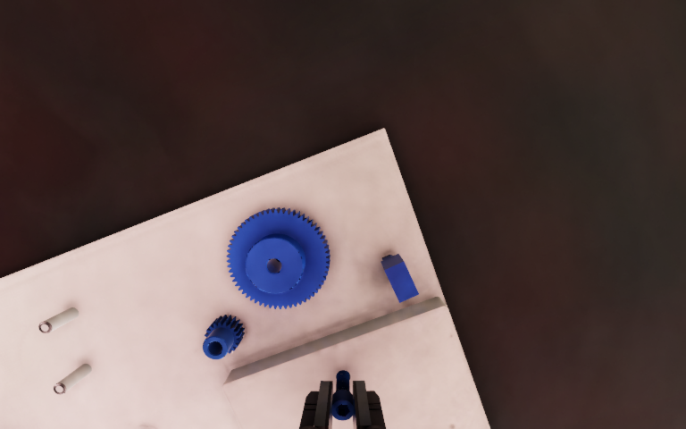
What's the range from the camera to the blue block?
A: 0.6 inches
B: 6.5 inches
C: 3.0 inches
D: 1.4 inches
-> B: 6.5 inches
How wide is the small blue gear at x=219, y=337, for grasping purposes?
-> 0.8 inches.
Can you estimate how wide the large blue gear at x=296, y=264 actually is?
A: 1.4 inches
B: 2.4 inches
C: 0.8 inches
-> B: 2.4 inches
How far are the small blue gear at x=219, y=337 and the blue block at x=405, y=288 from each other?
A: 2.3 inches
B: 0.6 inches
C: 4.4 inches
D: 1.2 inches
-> C: 4.4 inches
